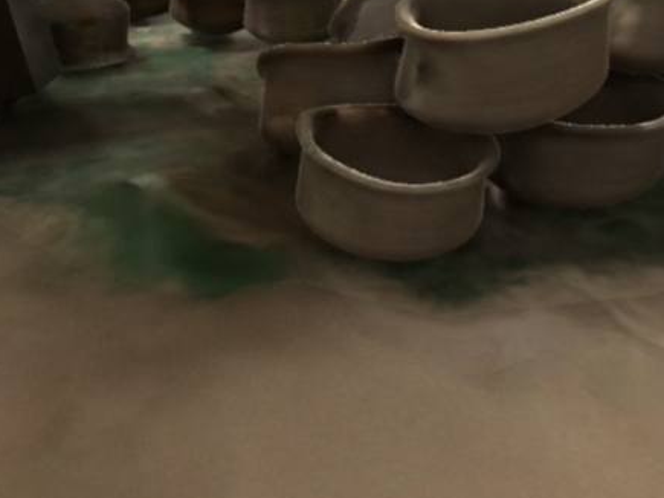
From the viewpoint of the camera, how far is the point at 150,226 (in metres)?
0.628

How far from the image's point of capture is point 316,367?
0.463 metres

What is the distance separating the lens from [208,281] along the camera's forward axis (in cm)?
56.2

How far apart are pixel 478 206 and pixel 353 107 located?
0.172 metres

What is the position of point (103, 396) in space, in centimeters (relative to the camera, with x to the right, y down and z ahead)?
(-17.4, 11.2, 44.2)

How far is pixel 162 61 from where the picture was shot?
112.3cm

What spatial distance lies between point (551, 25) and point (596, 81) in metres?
0.078

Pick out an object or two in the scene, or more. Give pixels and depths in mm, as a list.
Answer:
- tilted grey pot (553, 32): 492 mm
- low pot (406, 164): 679 mm

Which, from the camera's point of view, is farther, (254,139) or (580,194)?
(254,139)

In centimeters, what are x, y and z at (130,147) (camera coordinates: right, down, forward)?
(-26.0, -12.5, 79.1)

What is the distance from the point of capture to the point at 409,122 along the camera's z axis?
0.644 m

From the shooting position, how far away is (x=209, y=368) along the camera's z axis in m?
0.466

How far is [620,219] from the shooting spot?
637mm

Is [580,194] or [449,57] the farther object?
[580,194]

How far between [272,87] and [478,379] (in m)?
0.402

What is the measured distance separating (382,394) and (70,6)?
0.906m

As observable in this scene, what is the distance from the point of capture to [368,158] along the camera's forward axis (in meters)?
0.678
